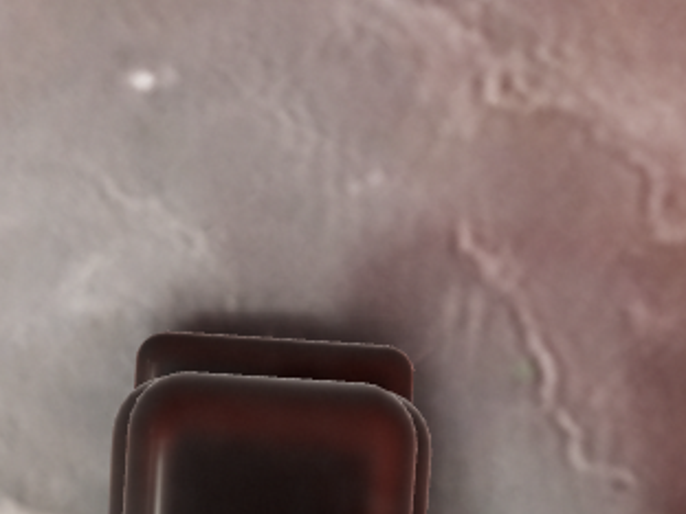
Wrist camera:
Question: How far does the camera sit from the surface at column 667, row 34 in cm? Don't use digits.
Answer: twelve centimetres

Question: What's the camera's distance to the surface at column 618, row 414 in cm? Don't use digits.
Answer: twelve centimetres

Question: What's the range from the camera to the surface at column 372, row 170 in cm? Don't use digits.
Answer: twelve centimetres

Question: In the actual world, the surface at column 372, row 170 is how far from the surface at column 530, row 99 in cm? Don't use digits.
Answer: two centimetres

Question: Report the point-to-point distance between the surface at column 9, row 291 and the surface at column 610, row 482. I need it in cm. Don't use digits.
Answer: seven centimetres

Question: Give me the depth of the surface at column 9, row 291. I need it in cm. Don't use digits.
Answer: twelve centimetres

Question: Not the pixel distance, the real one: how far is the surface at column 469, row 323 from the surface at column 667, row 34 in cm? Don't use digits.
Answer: four centimetres

